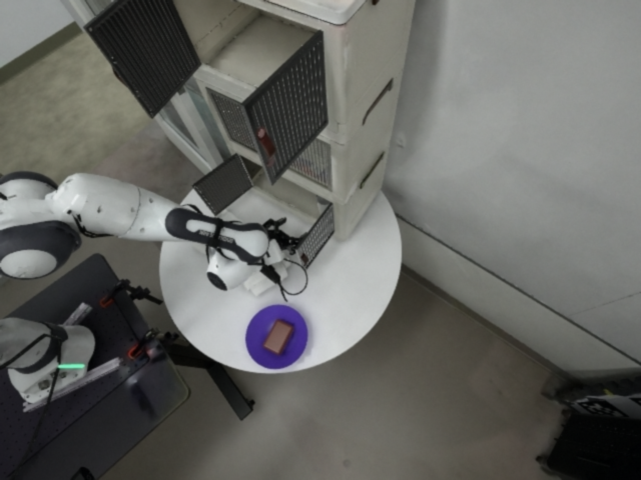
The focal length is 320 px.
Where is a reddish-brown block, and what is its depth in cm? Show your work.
Pixel: (280, 338)
Edges: (271, 351), (285, 323)
Size in the image = sqrt((285 - 271)**2 + (351 - 323)**2) = 31 px
Real size ~ 9.7 cm
Distance from the camera = focal length * real size / size in the image = 320 * 9.7 / 31 = 100.1 cm
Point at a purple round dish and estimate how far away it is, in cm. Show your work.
Pixel: (260, 322)
Edges: (276, 305), (276, 369)
Size in the image = 369 - 305 = 64 px
Real size ~ 19.7 cm
Distance from the camera = focal length * real size / size in the image = 320 * 19.7 / 64 = 98.5 cm
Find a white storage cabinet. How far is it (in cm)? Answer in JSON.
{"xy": [275, 103], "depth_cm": 51.5}
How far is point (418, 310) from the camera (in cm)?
181.9
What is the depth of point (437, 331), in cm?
176.7
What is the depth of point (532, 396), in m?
1.612
